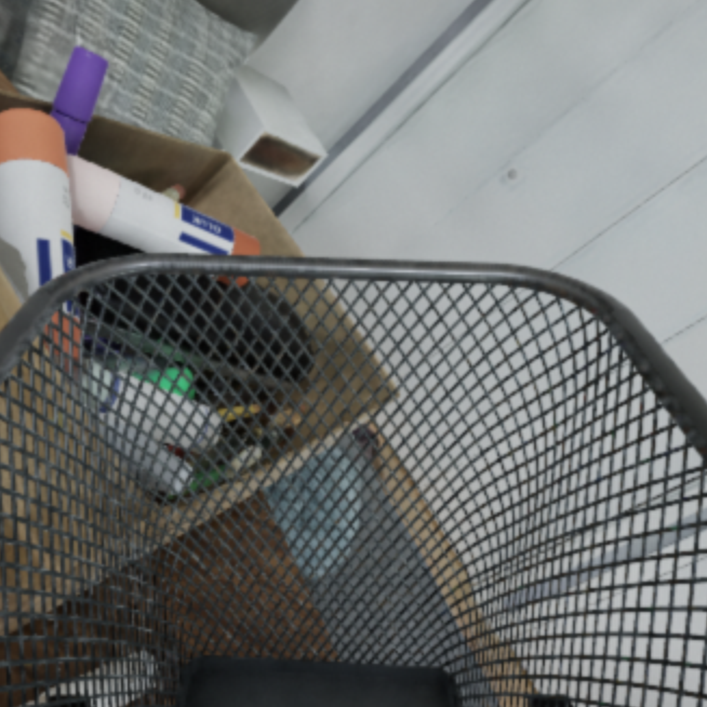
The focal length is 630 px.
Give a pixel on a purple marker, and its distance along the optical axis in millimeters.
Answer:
[68,107], 271 millimeters

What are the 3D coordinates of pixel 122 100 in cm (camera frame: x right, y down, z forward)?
(-41.6, -45.5, 108.5)

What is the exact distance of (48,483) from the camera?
0.10 m

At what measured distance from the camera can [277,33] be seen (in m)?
1.82

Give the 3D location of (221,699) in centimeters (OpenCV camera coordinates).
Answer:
(-3.2, 8.3, 15.4)

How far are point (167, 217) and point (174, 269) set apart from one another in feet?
0.63

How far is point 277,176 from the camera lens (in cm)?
189.0

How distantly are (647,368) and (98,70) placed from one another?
27.1cm

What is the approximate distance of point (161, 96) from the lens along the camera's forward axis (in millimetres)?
1146

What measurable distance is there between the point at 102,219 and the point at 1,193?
52mm

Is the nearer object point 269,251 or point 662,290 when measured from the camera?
point 269,251

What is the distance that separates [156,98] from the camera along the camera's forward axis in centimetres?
113.9

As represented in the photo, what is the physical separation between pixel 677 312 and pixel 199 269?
6.575 feet

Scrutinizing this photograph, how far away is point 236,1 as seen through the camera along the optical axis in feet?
4.52

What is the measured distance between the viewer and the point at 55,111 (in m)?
0.27

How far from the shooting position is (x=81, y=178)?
0.27m

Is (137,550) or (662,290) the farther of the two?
(662,290)
